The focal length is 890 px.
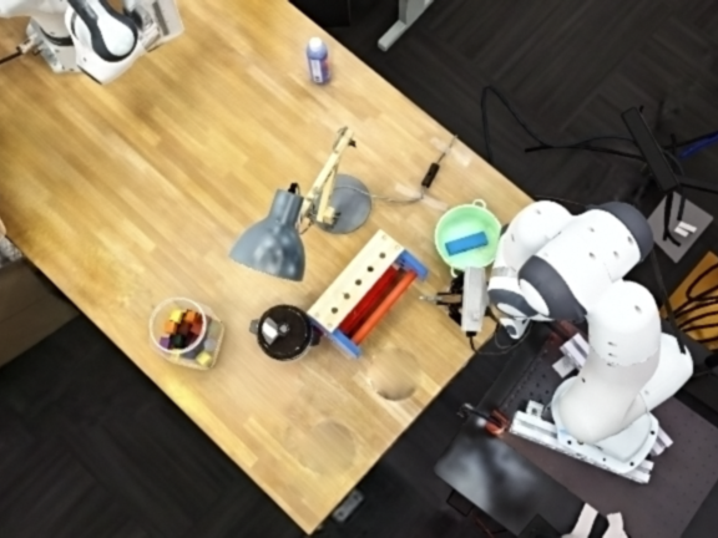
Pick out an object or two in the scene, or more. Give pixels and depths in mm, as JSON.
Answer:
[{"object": "grey desk lamp", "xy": [337, 214], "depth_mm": 2035}, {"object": "toy workbench", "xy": [372, 280], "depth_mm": 1940}, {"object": "black pot lid", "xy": [277, 338], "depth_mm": 1953}, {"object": "green bowl", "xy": [469, 214], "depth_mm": 2084}]

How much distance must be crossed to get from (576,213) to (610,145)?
268mm

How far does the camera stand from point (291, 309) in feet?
6.471

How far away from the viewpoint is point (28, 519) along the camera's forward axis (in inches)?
105.60

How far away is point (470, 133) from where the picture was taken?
9.761ft

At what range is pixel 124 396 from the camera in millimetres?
2774

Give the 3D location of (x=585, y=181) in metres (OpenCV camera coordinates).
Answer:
(0.739, -0.287, 2.918)

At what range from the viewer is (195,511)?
2.675 m

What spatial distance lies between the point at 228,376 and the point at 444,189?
668 mm

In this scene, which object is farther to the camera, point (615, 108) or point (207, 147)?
point (615, 108)

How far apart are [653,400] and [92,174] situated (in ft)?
4.549

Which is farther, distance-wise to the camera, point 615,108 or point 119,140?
point 615,108

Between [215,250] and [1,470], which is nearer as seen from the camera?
[215,250]

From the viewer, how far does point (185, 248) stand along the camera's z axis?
6.886ft

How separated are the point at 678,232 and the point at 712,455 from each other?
1.074 m

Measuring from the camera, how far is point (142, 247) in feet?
6.900

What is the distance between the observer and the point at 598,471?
1918 mm

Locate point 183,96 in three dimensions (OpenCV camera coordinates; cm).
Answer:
(-43.5, -42.9, 220.5)
